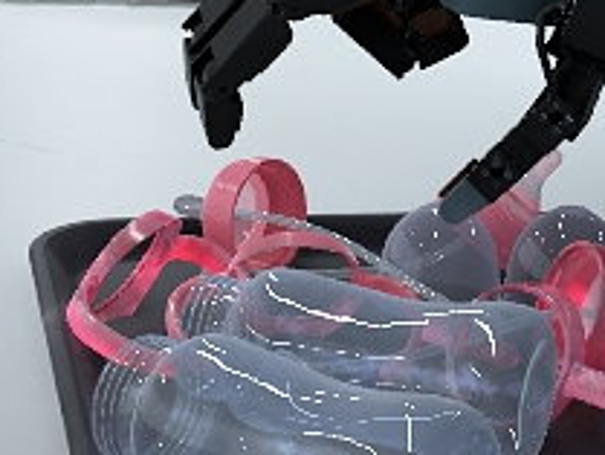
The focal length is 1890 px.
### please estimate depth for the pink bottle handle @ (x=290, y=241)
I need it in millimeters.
822 mm

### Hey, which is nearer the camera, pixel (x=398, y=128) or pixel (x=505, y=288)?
pixel (x=505, y=288)

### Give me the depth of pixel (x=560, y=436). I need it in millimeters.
772 mm

